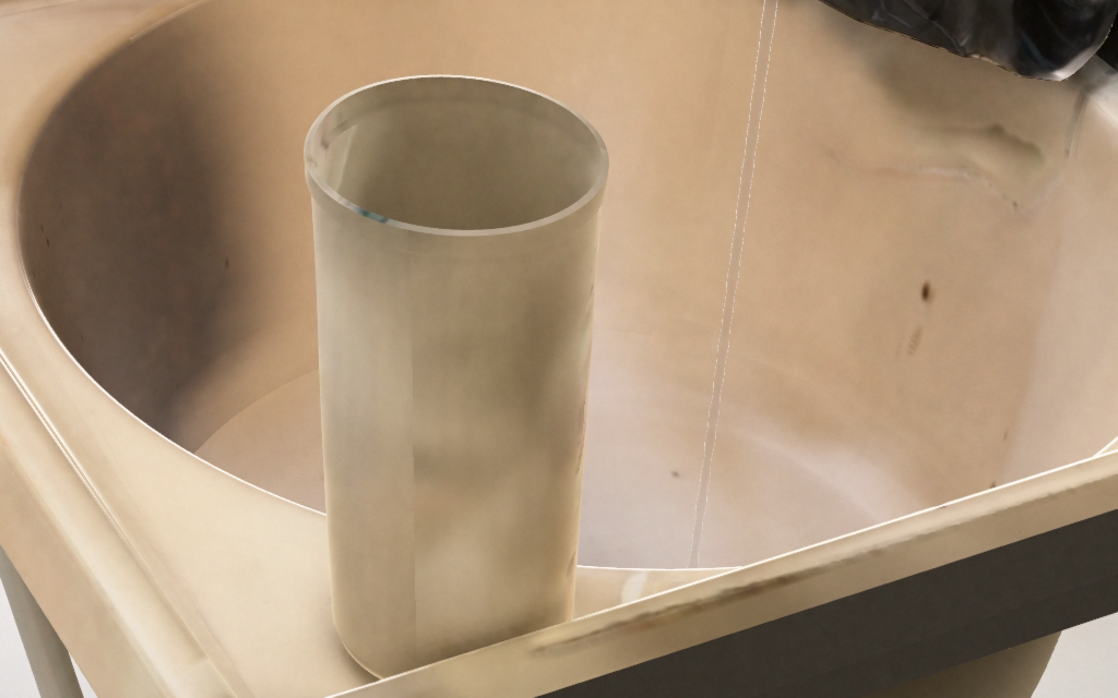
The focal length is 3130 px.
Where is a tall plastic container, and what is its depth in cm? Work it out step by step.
Position in the image: (420, 564)
Endpoints: (320, 382), (590, 365)
Apparent size = √((590 − 320)² + (382 − 365)²) = 271 px
Actual size ≈ 8.1 cm
Distance = focal length × actual size / apparent size = 3130 × 8.1 / 271 = 93.6 cm
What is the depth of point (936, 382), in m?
1.422
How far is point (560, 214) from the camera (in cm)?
88.9
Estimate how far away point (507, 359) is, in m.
0.907
